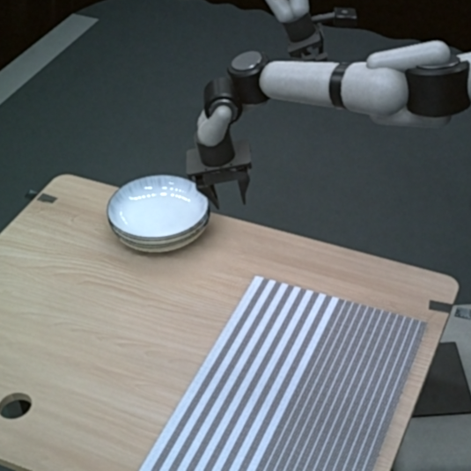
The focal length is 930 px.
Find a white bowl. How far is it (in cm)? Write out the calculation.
Pixel: (145, 198)
Endpoints: (107, 207), (207, 207)
Size in pixels = 207 - 107 = 100 px
True size ~ 17.9 cm
Distance = focal length * true size / size in pixels = 930 * 17.9 / 100 = 166.5 cm
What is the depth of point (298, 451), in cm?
131.0
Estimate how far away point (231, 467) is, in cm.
129.0
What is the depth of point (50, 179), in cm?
288.1
